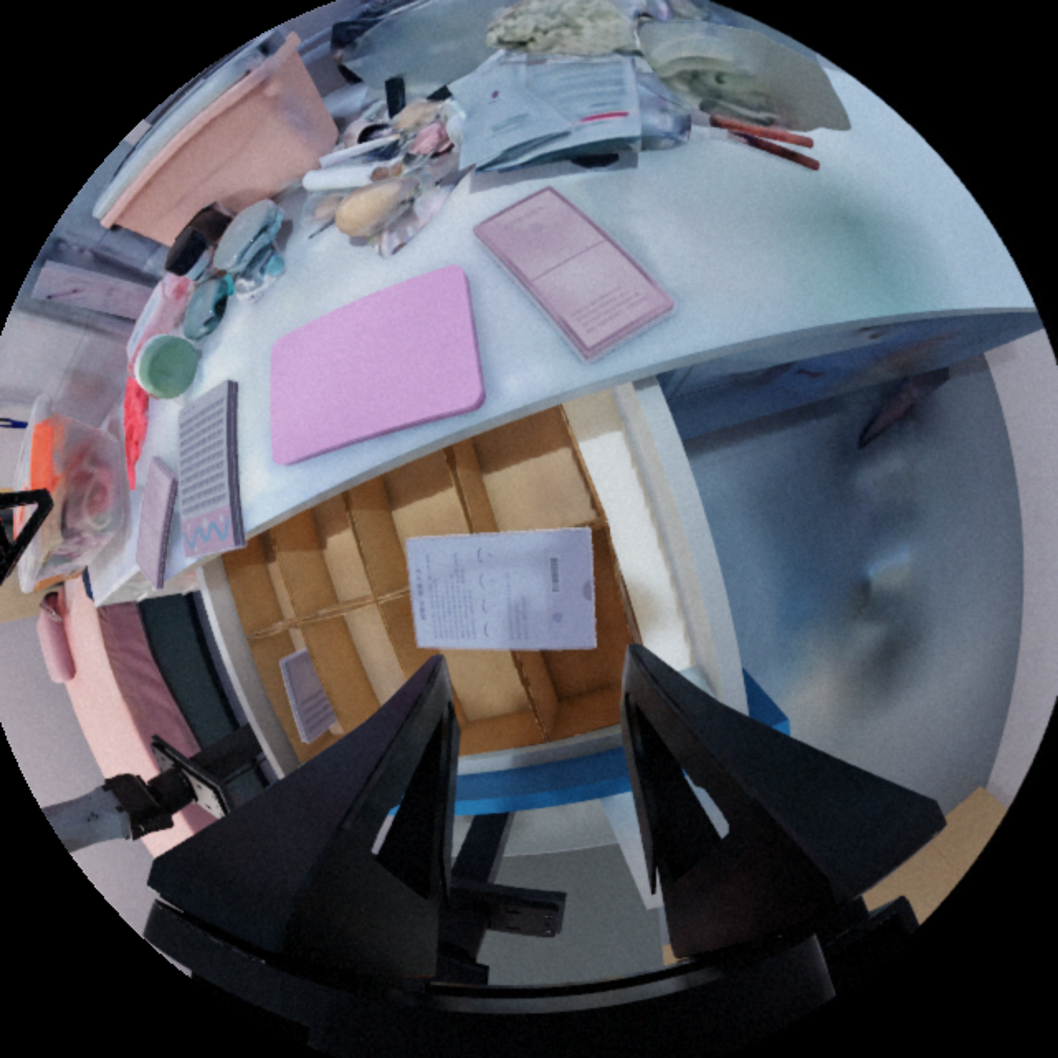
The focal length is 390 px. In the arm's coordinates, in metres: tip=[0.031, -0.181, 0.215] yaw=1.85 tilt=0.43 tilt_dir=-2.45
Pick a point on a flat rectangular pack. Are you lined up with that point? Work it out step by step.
Flat rectangular pack: pixel (465, 612)
Spot straight below the gripper: (572, 562)
Offset right in the image ≈ -0.089 m
Offset up in the image ≈ -0.040 m
Image right, in the arm's axes = (cos(yaw), sin(yaw)) = (cos(1.85), sin(1.85)) = (-0.276, 0.961)
Image up, in the arm's axes = (-sin(yaw), cos(yaw)) = (-0.961, -0.276)
Move = offset right * image right + offset up * image up = -0.089 * (-0.276, 0.961) + (-0.040) * (-0.961, -0.276) = (0.063, -0.074) m
Target = tip + move = (0.031, -0.181) + (0.063, -0.074) = (0.094, -0.255) m
Length of the move = sqrt(0.063^2 + (-0.074)^2) = 0.097 m
Lined up (within 0.02 m)? 0.097 >= 0.02, so no
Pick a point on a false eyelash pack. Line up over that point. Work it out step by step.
False eyelash pack: pixel (197, 483)
Spot straight below the gripper: (572, 562)
Offset right in the image ≈ -0.329 m
Offset up in the image ≈ 0.087 m
Image right, in the arm's axes = (cos(yaw), sin(yaw)) = (cos(1.85), sin(1.85)) = (-0.276, 0.961)
Image up, in the arm's axes = (-sin(yaw), cos(yaw)) = (-0.961, -0.276)
Move = offset right * image right + offset up * image up = -0.329 * (-0.276, 0.961) + 0.087 * (-0.961, -0.276) = (0.007, -0.340) m
Target = tip + move = (0.031, -0.181) + (0.007, -0.340) = (0.038, -0.521) m
Length of the move = sqrt(0.007^2 + (-0.340)^2) = 0.340 m
Lined up before moving (within 0.02 m)? 0.340 >= 0.02, so no
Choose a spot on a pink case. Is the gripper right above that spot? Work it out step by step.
Pink case: pixel (425, 369)
Spot straight below the gripper: (572, 562)
Offset right in the image ≈ -0.081 m
Offset up in the image ≈ 0.135 m
Image right, in the arm's axes = (cos(yaw), sin(yaw)) = (cos(1.85), sin(1.85)) = (-0.276, 0.961)
Image up, in the arm's axes = (-sin(yaw), cos(yaw)) = (-0.961, -0.276)
Move = offset right * image right + offset up * image up = -0.081 * (-0.276, 0.961) + 0.135 * (-0.961, -0.276) = (-0.107, -0.115) m
Target = tip + move = (0.031, -0.181) + (-0.107, -0.115) = (-0.076, -0.296) m
Length of the move = sqrt((-0.107)^2 + (-0.115)^2) = 0.157 m
Lined up (within 0.02 m)? 0.157 >= 0.02, so no
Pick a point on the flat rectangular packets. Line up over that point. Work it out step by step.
Flat rectangular packets: pixel (614, 106)
Spot straight below the gripper: (572, 562)
Offset right in the image ≈ 0.069 m
Offset up in the image ≈ 0.357 m
Image right, in the arm's axes = (cos(yaw), sin(yaw)) = (cos(1.85), sin(1.85)) = (-0.276, 0.961)
Image up, in the arm's axes = (-sin(yaw), cos(yaw)) = (-0.961, -0.276)
Move = offset right * image right + offset up * image up = 0.069 * (-0.276, 0.961) + 0.357 * (-0.961, -0.276) = (-0.362, -0.032) m
Target = tip + move = (0.031, -0.181) + (-0.362, -0.032) = (-0.331, -0.213) m
Length of the move = sqrt((-0.362)^2 + (-0.032)^2) = 0.363 m
Lined up before moving (within 0.02 m)? 0.363 >= 0.02, so no
